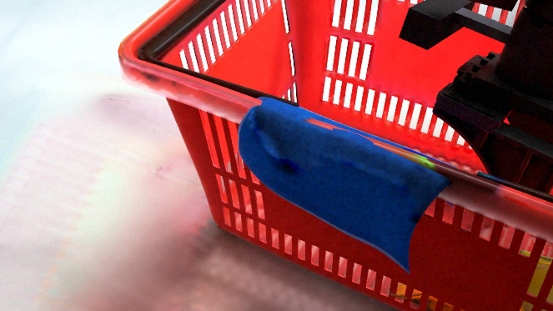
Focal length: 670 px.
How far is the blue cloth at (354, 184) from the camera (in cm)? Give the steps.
Actual size ≈ 14.5 cm
Opposite edges: (237, 129), (421, 215)
Size in the image = √((421 - 237)² + (215 - 129)²) = 203 px
Distance = focal length · actual size / size in the image = 670 · 14.5 / 203 = 47.9 cm
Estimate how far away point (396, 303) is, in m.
0.638
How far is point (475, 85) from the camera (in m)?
0.513
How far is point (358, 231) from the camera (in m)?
0.488
